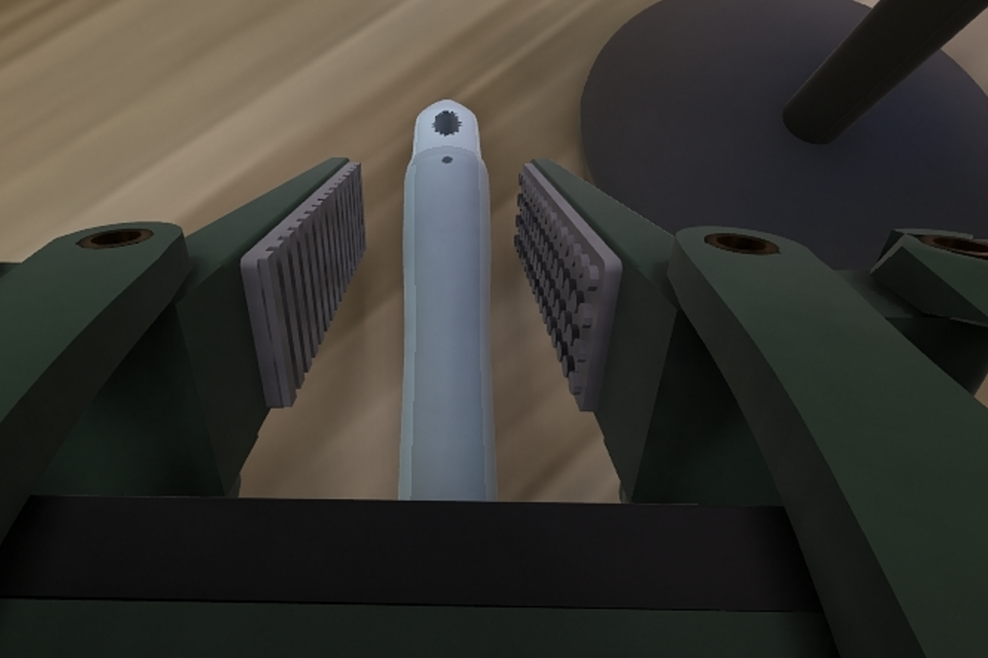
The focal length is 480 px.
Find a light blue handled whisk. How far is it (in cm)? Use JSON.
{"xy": [446, 363], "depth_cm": 11.1}
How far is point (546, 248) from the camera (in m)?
0.083
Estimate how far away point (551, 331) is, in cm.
7.8
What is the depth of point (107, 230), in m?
0.046
